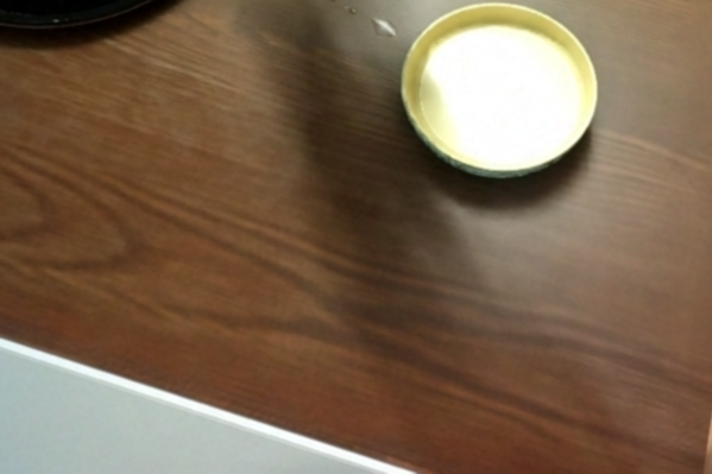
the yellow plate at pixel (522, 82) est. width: 7.3 inches.
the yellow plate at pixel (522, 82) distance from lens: 26.7 inches.
